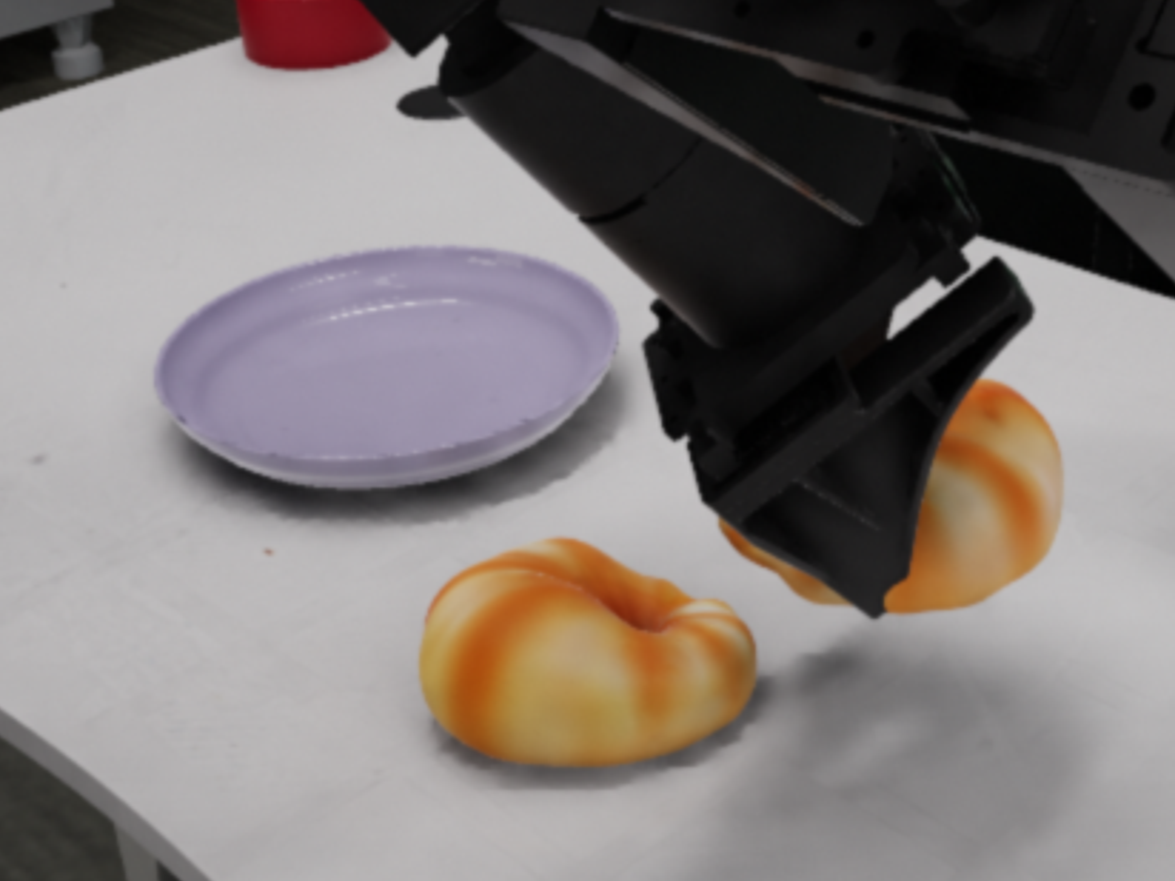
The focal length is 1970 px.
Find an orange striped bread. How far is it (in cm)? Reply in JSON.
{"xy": [588, 677], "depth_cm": 62.3}
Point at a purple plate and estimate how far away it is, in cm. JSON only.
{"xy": [486, 374], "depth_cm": 87.1}
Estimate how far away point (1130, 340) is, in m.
0.888
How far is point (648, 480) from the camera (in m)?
0.794
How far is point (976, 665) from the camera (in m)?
0.680
